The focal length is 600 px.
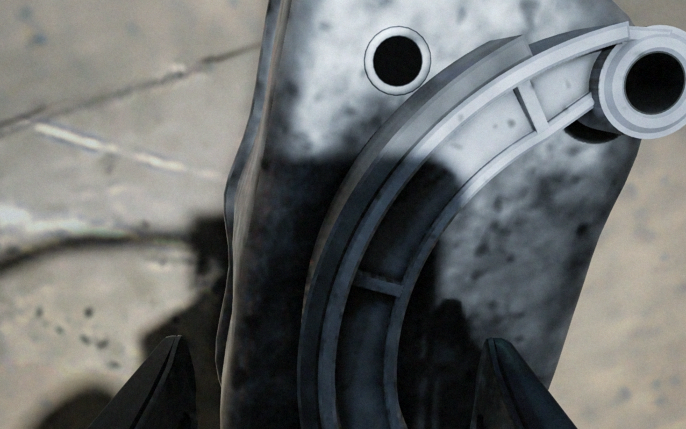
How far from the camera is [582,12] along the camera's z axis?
123 mm

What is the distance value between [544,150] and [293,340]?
70 mm

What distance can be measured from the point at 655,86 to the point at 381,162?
0.183 feet

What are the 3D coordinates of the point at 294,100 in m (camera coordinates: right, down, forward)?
(-0.010, -0.024, 0.126)

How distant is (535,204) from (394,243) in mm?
37

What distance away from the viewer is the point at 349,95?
0.414 feet

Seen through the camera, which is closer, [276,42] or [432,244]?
[432,244]

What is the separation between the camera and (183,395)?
98 millimetres

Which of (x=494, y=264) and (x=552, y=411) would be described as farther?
(x=494, y=264)

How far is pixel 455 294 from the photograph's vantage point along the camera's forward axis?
0.137 m

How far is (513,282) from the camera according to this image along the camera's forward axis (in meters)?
0.138

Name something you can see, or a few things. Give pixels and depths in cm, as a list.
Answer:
- brake shoe [416,203]: 11.4 cm

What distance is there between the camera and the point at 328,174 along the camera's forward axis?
5.14 inches

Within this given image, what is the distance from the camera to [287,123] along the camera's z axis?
5.02 inches

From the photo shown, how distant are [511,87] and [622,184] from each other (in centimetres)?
4.9

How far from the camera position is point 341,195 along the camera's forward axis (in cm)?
11.8

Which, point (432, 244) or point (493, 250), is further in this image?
point (493, 250)

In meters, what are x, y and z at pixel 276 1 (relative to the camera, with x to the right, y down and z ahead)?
(-0.018, -0.057, 0.163)
